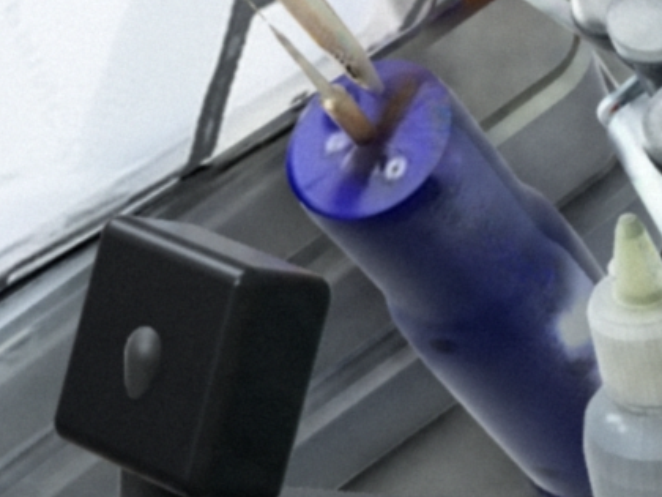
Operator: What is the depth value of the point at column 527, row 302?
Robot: 926 mm
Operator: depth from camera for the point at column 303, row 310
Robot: 805 mm
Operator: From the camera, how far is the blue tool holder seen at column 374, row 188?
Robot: 892 mm
